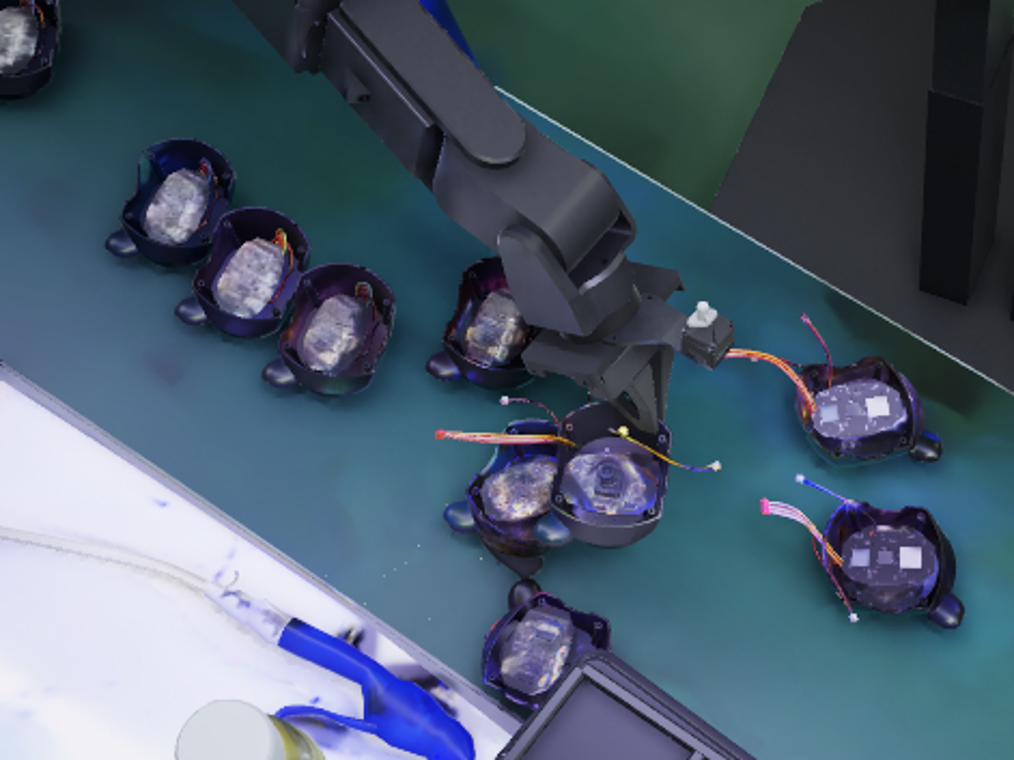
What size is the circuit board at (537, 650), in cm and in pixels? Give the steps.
True size ≈ 6.2 cm
Edges: (518, 688), (558, 609)
Size in the image = √((558 − 518)² + (688 − 609)²) = 89 px
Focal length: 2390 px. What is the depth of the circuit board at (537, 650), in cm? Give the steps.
Distance = focal length × true size ÷ size in the image = 2390 × 6.2 ÷ 89 = 166.5 cm
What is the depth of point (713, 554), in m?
1.690
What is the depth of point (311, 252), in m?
1.823
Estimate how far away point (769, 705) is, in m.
1.637
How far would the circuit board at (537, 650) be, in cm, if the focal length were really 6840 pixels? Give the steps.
Distance = focal length × true size ÷ size in the image = 6840 × 6.2 ÷ 89 = 476.5 cm
